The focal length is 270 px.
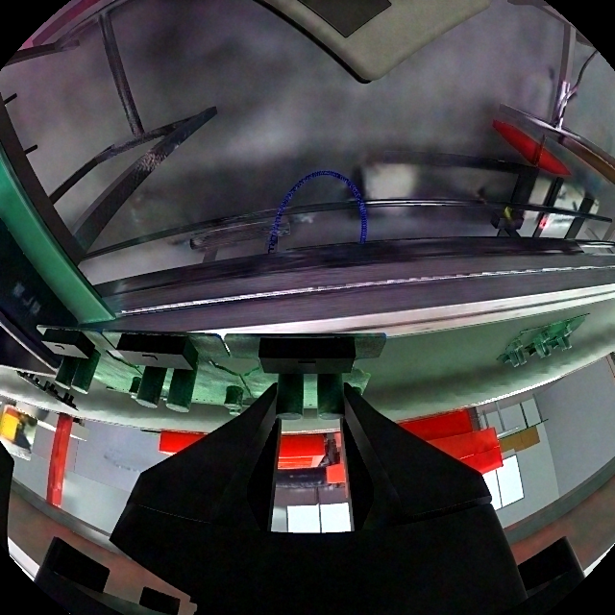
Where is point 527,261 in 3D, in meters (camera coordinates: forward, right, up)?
(0.244, 0.266, 0.055)

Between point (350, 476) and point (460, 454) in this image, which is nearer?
point (350, 476)

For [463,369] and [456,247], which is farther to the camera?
[463,369]

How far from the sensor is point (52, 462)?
19.82 inches

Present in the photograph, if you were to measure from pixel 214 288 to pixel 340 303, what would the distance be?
0.419ft

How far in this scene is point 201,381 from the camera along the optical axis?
12.6 cm

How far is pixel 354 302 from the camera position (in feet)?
0.77

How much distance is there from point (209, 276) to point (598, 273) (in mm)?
539

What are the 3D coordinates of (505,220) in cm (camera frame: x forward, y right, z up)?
(35.8, 34.5, 15.1)

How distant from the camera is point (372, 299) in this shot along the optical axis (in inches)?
9.17

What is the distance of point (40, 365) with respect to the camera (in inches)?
7.71

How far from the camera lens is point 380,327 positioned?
242 millimetres

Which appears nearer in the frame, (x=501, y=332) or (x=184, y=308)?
(x=184, y=308)

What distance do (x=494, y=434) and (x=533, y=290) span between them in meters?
0.70

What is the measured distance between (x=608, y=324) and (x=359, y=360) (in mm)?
606

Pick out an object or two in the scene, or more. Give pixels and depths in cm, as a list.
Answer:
- circuit board [291,356]: 8.7 cm
- red post [59,465]: 51.5 cm

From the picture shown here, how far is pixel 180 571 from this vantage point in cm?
2.4

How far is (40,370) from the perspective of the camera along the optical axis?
192mm
